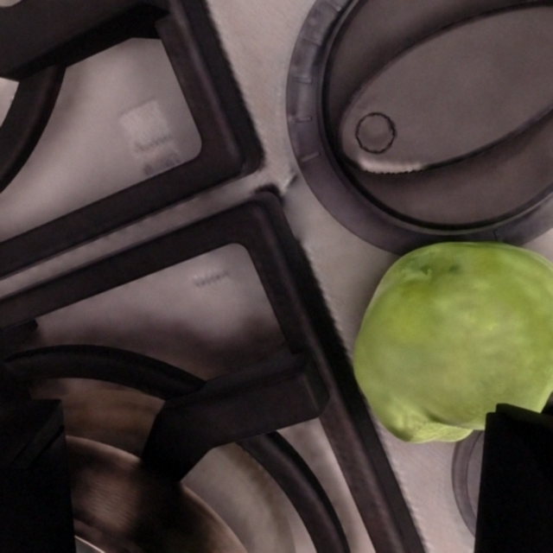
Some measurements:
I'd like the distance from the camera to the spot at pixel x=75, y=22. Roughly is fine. approximately 10 centimetres
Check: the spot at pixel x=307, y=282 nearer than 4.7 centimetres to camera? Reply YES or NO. NO
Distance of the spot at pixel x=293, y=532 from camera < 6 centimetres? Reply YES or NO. NO
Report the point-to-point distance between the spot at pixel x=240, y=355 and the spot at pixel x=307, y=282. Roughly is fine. approximately 2 centimetres
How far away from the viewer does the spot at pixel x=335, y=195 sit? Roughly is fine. approximately 11 centimetres
